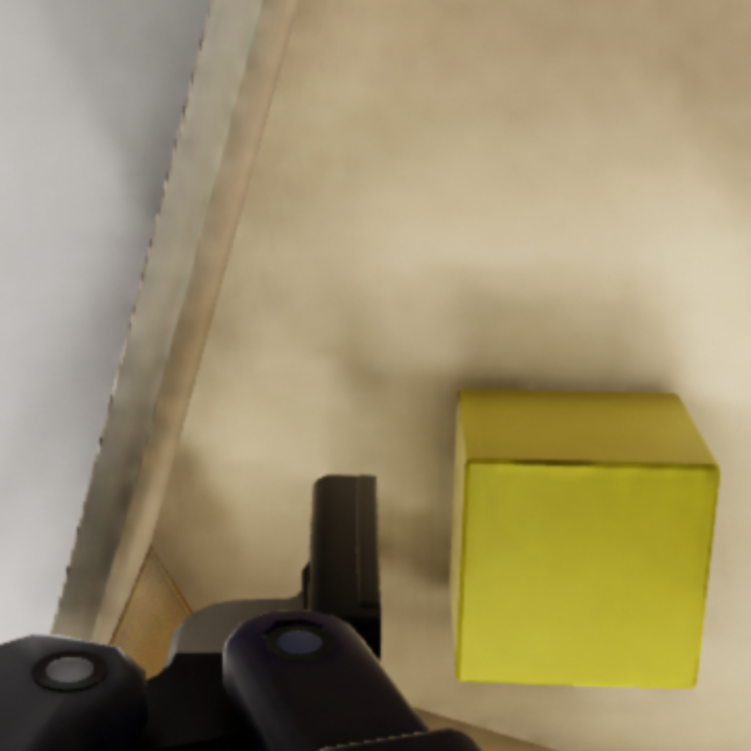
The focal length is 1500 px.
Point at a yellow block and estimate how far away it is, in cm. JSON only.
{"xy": [591, 606], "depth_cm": 17.9}
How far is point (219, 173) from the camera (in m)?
0.135
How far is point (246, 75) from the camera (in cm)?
13.3
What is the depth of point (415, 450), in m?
0.203
